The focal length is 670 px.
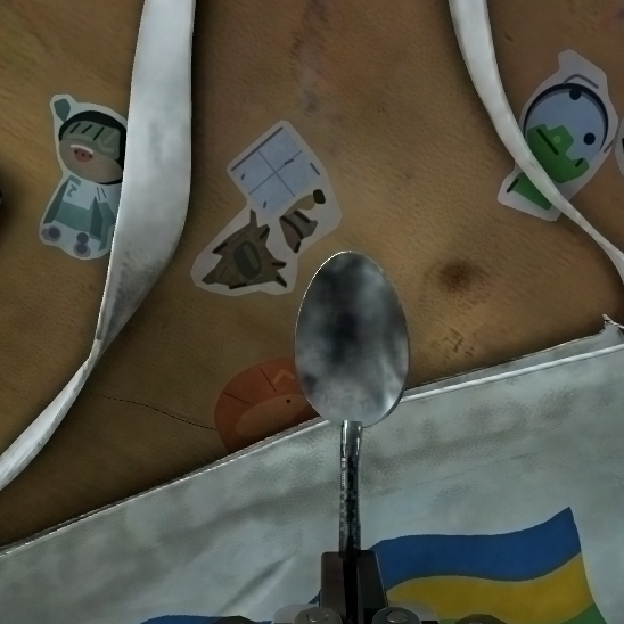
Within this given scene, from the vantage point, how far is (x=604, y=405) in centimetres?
25.7

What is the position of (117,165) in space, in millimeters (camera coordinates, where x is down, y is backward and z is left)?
(-58, -265, 77)

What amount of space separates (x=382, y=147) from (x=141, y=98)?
9.5 cm

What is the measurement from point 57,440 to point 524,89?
0.241 m

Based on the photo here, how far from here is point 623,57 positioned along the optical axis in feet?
0.839

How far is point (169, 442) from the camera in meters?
0.289

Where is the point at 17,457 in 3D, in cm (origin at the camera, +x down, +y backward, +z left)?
(5.9, -27.2, 12.0)

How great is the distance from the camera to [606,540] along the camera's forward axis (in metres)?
0.290

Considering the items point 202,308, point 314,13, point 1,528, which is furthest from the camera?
point 1,528

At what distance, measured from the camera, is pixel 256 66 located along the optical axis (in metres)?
0.257

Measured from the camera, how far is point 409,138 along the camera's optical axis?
26.2 centimetres

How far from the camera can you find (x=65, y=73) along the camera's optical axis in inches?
10.15

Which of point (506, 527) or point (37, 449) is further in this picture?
point (506, 527)

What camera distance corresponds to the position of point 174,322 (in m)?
0.278

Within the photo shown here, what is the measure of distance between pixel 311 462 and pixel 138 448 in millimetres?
76

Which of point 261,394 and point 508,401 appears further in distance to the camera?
point 261,394

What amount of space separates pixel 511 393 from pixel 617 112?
11.8 centimetres
